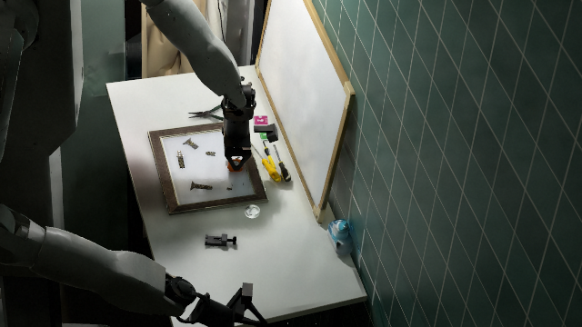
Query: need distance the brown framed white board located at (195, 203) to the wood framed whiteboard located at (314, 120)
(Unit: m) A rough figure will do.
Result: 0.4
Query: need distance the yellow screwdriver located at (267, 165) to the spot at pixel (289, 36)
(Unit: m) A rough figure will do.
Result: 0.3
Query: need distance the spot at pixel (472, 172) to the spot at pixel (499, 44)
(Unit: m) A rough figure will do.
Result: 0.3
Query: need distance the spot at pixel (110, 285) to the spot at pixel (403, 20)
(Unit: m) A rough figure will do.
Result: 0.8
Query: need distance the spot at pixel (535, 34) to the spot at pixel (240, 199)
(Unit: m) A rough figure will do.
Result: 1.4
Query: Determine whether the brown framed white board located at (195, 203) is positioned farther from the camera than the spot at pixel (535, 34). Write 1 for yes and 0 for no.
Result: 1
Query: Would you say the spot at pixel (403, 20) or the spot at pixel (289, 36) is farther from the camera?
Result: spot at pixel (289, 36)
